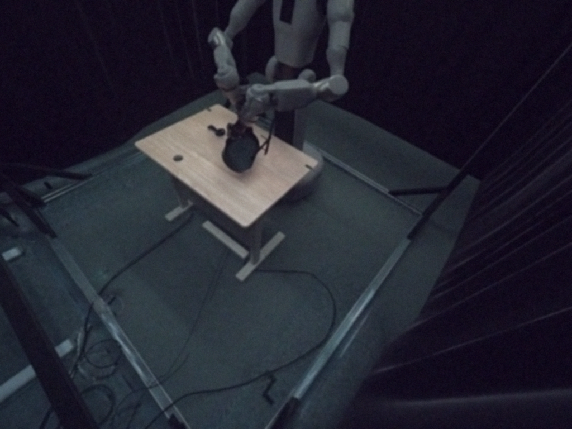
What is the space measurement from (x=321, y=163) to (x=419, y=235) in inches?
37.72

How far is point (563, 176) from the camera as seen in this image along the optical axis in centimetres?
123.9

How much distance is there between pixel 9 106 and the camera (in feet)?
5.108

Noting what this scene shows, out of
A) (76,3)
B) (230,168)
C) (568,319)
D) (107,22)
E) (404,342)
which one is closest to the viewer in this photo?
(568,319)

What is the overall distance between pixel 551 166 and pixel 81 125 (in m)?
3.113

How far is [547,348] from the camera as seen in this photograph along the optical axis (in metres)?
0.531

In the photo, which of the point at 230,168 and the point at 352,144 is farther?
the point at 352,144

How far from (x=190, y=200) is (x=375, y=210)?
56.83 inches

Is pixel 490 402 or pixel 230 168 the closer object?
pixel 490 402

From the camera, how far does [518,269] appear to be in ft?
3.370

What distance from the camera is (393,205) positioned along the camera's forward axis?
2154 mm

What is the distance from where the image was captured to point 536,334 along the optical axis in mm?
550

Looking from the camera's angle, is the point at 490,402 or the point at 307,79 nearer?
the point at 490,402

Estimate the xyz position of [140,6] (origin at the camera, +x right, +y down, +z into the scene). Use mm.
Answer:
(-1114, -1592, 1927)

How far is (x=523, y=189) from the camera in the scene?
5.220 feet

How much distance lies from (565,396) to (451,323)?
27.73 inches

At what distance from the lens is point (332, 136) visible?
267.7 centimetres

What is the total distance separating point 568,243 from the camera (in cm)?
86.4

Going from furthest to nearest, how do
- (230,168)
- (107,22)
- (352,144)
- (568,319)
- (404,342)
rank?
(352,144), (107,22), (404,342), (230,168), (568,319)

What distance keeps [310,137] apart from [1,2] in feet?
7.213

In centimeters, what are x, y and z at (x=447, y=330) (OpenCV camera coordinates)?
(70.1, 50.3, 109.2)

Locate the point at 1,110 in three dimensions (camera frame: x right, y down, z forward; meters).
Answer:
(-1.759, -0.644, 1.556)

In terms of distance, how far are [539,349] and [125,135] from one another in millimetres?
2762
